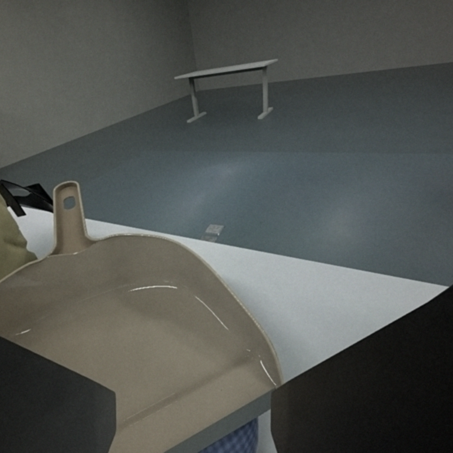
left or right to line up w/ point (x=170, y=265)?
Left.
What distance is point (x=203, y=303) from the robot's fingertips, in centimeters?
Approximately 17.5 cm.
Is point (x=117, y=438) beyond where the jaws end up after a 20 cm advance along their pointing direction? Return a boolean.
False
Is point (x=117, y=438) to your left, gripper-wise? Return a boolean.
True
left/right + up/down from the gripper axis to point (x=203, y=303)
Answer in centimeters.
0.4 cm to the right, then 3.0 cm down.
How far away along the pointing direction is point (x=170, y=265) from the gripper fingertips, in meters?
Approximately 0.193 m.
